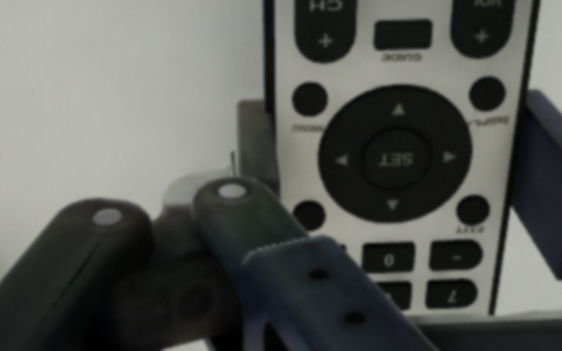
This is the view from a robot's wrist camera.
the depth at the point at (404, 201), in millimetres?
164 millimetres.
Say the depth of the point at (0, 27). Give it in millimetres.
219 millimetres.
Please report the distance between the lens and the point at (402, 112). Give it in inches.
6.1 inches.
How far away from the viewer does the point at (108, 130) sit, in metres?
0.235 metres.
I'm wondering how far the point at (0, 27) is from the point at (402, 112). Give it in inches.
4.7 inches.
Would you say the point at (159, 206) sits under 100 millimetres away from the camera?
No.
